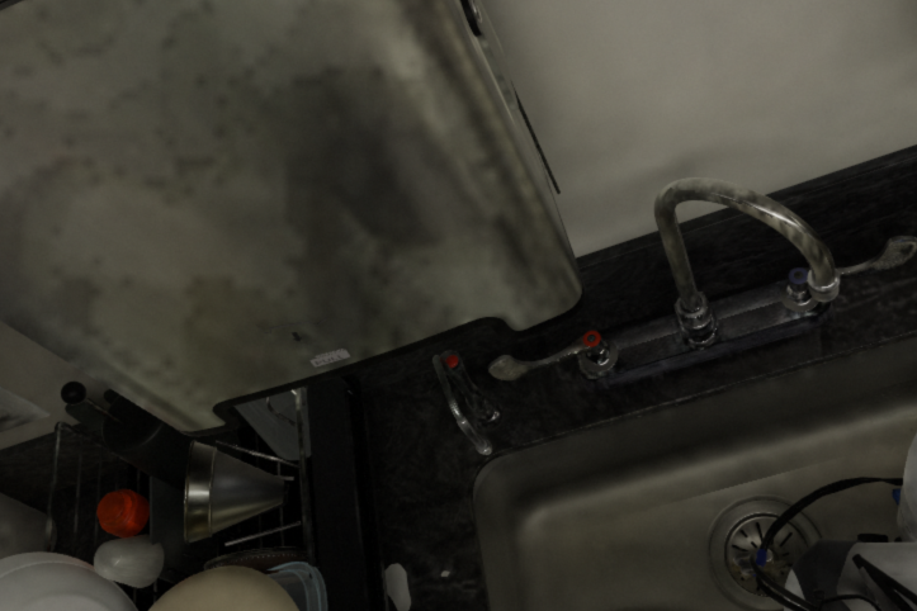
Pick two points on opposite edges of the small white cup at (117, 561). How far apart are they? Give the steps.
Physical size ≈ 5.9 cm
Endpoints: (93, 561), (163, 561)
Size in the image = 163 - 93 = 70 px
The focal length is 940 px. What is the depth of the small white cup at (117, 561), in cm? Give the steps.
Distance = focal length · physical size / size in the image = 940 · 5.9 / 70 = 79.2 cm
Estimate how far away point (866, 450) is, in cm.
98.6
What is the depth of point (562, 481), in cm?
104.6
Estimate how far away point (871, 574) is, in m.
0.561
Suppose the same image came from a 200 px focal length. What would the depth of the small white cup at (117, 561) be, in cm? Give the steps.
Distance = focal length · physical size / size in the image = 200 · 5.9 / 70 = 16.9 cm
